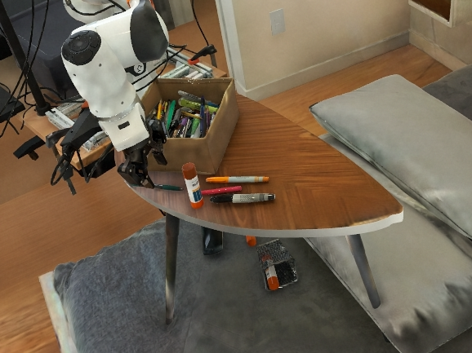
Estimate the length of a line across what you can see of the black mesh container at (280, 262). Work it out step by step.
True size ~ 9.8 cm
Endpoints: (261, 268), (295, 259)
Size in the image = sqrt((295 - 261)**2 + (268 - 259)**2) = 35 px
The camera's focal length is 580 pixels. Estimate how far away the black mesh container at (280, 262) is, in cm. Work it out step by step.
Distance = focal length * true size / size in the image = 580 * 9.8 / 35 = 162.4 cm
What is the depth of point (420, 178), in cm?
155.3
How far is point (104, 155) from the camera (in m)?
1.05
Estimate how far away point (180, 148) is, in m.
1.25
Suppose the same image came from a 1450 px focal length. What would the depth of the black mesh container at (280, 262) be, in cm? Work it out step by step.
Distance = focal length * true size / size in the image = 1450 * 9.8 / 35 = 406.0 cm
